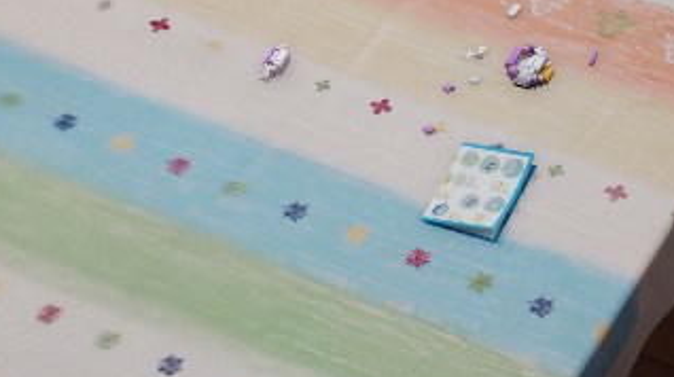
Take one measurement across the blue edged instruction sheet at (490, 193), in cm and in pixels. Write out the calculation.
Physical size ≈ 6.8 cm
Endpoints: (449, 171), (514, 206)
Size in pixels = √((514 - 449)² + (206 - 171)²) = 74 px
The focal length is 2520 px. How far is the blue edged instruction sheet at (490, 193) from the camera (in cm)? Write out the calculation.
Depth = focal length × physical size / size in pixels = 2520 × 6.8 / 74 = 231.6 cm
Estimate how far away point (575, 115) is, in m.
2.268
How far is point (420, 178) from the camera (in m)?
2.207
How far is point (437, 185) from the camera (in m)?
2.202
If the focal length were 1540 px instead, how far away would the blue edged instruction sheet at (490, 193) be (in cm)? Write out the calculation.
Depth = focal length × physical size / size in pixels = 1540 × 6.8 / 74 = 141.5 cm
